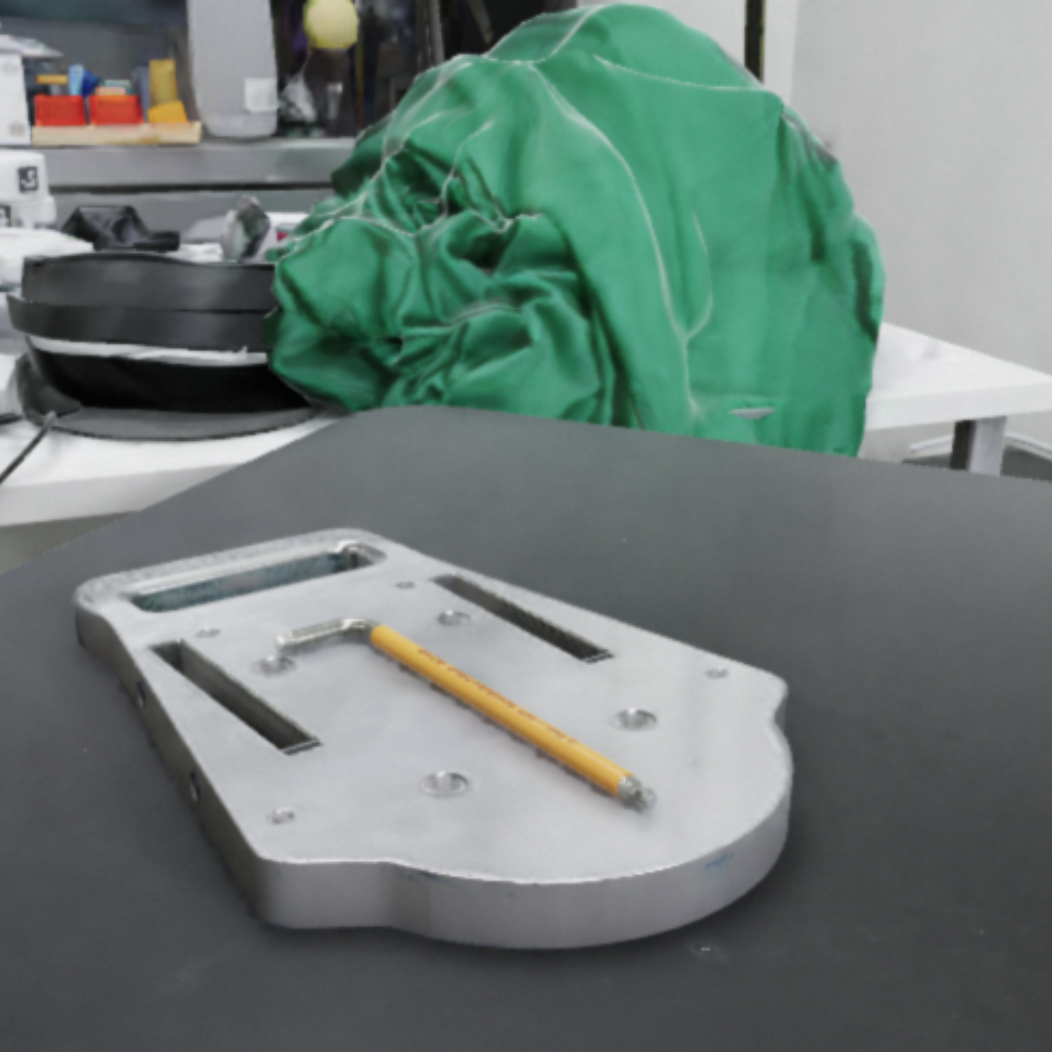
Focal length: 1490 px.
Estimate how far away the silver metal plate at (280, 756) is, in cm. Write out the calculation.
True size ≈ 20.5 cm
Edges: (136, 711), (791, 772)
Size in the image = √((791 − 136)² + (772 − 711)²) = 658 px
Distance = focal length × true size ÷ size in the image = 1490 × 20.5 ÷ 658 = 46.4 cm
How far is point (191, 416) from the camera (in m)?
0.924
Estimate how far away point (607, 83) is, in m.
0.964
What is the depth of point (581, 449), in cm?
80.7
